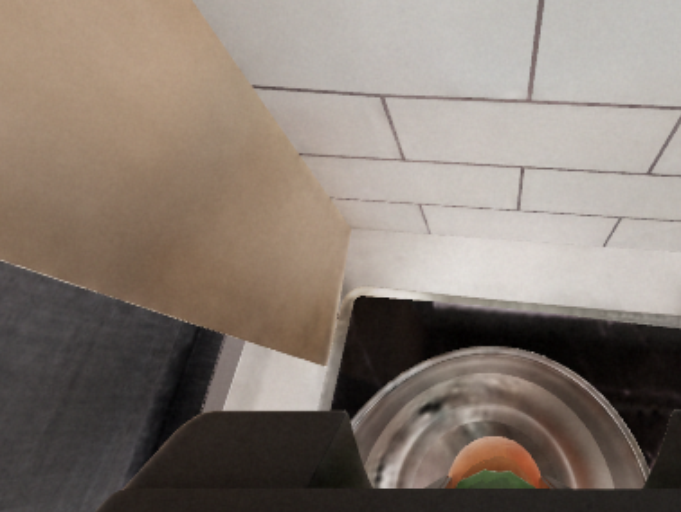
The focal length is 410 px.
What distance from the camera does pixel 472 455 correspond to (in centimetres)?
14.6

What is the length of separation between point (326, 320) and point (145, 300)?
110 mm

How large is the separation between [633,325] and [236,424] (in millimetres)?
196

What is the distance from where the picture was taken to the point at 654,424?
0.155m

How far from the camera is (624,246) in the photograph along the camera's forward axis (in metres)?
0.188

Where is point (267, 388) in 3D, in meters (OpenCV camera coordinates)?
(-0.028, 0.066, 0.236)

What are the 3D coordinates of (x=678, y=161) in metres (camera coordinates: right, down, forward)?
(0.124, -0.035, 0.120)

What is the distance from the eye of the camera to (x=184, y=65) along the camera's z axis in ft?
0.421

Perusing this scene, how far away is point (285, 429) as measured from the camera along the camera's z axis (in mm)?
52

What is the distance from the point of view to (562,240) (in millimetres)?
201

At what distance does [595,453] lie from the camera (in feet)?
0.497

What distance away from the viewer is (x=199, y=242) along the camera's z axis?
14.0cm

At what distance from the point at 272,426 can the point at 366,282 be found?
18.7 cm

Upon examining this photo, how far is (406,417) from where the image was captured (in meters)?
0.190

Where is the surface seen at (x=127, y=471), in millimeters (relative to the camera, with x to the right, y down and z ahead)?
(-112, 126, 304)

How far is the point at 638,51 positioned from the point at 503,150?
6.0cm

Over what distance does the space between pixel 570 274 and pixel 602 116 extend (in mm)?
107

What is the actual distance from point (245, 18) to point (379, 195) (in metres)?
0.098
